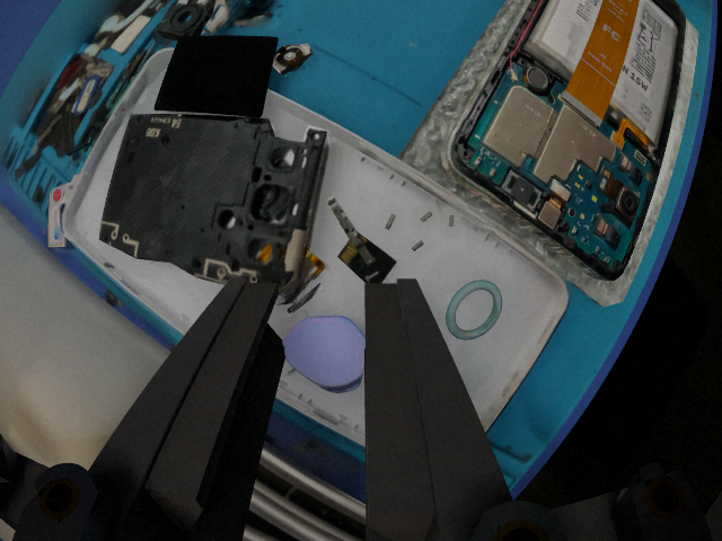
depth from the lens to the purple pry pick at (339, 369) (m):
0.090
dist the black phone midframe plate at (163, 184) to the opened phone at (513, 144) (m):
0.105
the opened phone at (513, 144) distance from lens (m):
0.094
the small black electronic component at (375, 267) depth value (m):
0.103
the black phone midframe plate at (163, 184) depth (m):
0.095
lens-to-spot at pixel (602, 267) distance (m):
0.097
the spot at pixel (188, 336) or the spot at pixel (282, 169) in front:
spot at pixel (188, 336)
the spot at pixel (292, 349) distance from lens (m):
0.090
